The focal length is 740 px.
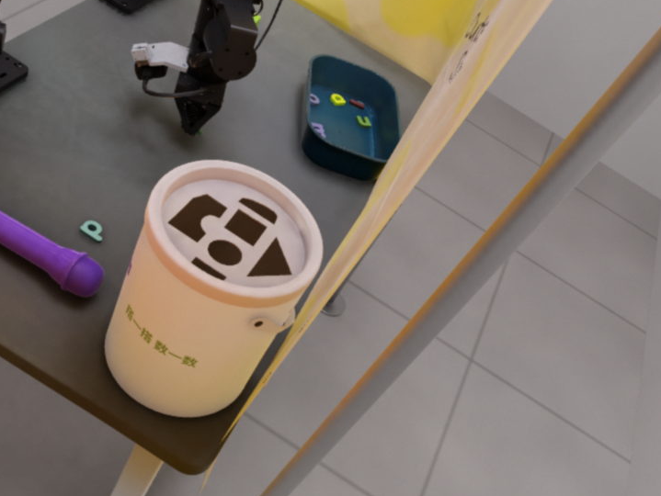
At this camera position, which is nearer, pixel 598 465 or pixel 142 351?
pixel 142 351

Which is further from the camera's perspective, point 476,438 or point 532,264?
point 532,264

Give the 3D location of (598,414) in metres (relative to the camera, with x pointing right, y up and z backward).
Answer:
(0.793, -0.501, -2.250)

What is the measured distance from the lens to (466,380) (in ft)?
6.93

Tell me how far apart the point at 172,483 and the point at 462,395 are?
89.2 cm

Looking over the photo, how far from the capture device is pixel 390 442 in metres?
1.85

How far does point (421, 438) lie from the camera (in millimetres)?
1906

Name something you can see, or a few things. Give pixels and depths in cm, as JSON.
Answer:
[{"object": "blue plastic tray", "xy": [331, 76], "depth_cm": 136.3}, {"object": "white shape sorter bucket", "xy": [183, 354], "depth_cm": 72.9}, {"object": "purple toy", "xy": [42, 251], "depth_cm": 83.7}, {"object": "sorting lid", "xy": [294, 222], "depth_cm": 78.2}]

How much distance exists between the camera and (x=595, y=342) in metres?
2.48

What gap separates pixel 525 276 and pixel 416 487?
1.00 meters

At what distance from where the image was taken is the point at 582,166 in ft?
1.14

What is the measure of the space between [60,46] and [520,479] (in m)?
1.53

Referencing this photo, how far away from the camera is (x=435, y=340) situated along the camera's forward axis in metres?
2.17

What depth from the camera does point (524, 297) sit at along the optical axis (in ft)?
8.14

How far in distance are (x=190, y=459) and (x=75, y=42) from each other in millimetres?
730

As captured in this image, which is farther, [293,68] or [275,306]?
[293,68]

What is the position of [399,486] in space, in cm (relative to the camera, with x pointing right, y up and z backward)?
(16.7, -58.1, -177.8)

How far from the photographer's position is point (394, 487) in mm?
1771
